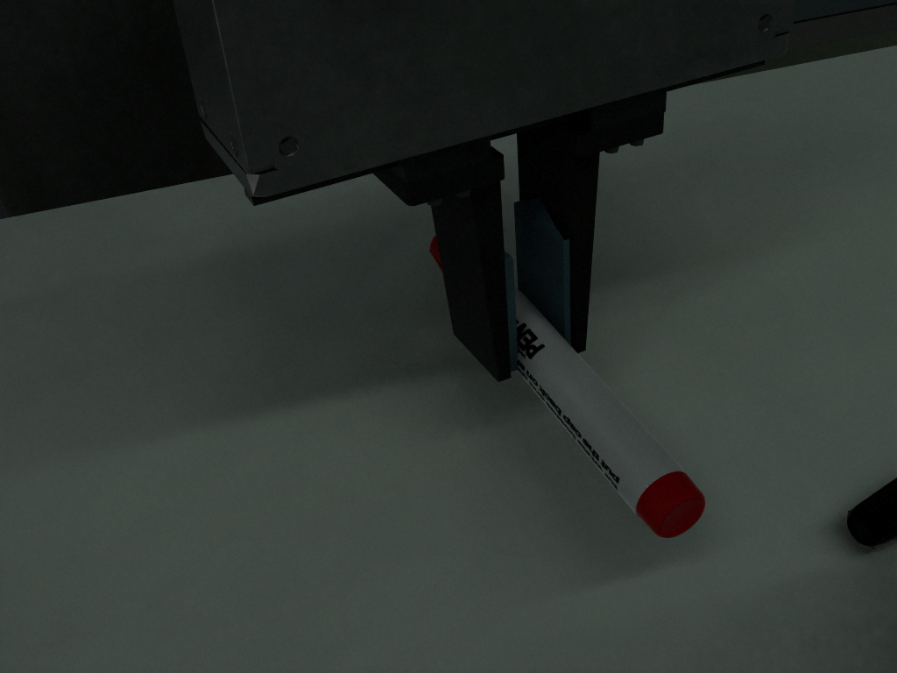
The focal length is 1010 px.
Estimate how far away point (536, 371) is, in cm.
28.5
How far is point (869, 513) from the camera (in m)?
0.272
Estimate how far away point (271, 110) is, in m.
0.215
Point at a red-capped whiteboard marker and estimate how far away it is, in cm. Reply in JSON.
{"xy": [602, 432], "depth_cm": 26.4}
